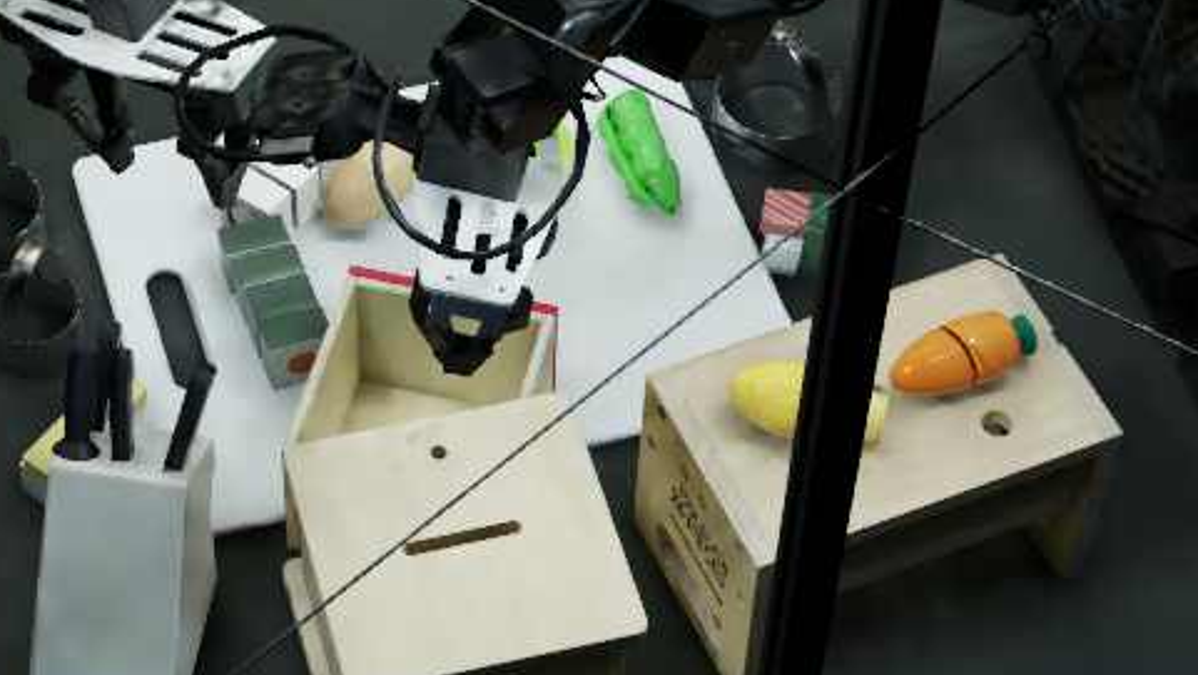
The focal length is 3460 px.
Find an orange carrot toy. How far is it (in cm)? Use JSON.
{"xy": [987, 349], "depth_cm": 174.2}
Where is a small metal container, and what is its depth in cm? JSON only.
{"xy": [41, 357], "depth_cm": 190.0}
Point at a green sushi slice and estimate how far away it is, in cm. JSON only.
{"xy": [300, 300], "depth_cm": 189.8}
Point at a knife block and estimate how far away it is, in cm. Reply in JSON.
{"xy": [108, 653], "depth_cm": 173.6}
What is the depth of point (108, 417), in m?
1.783
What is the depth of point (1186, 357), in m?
1.945
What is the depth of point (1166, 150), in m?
1.965
